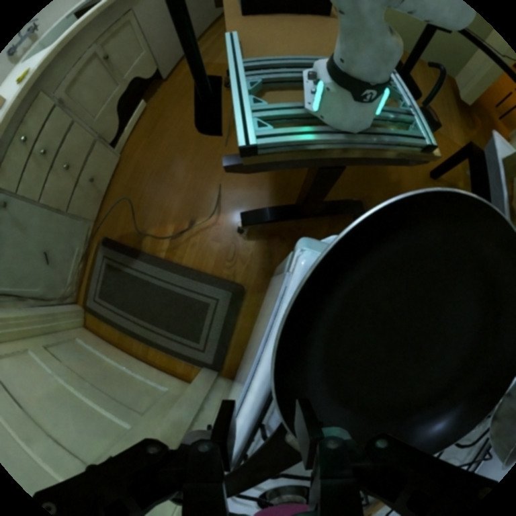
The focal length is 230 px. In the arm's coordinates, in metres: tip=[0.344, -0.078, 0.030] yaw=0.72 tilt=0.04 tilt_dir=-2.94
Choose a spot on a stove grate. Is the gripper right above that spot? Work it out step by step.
Stove grate: at (250, 439)
Going straight down, the gripper lands at: (266, 351)
Gap right in the image: about -0.017 m
Gap up in the image: about -0.114 m
Image right, in the arm's axes = (cos(yaw), sin(yaw)) = (cos(0.72), sin(0.72)) = (0.752, 0.659)
Image up, in the arm's axes = (-sin(yaw), cos(yaw)) = (-0.659, 0.752)
Move = gap right * image right + gap up * image up = -0.017 * (0.752, 0.659) + (-0.114) * (-0.659, 0.752) = (0.062, -0.097) m
Goal = tip + move = (0.344, -0.078) + (0.062, -0.097) = (0.406, -0.175) m
Length of the move = sqrt(0.062^2 + (-0.097)^2) = 0.115 m
Lined up (within 0.02 m)? 0.115 >= 0.02, so no
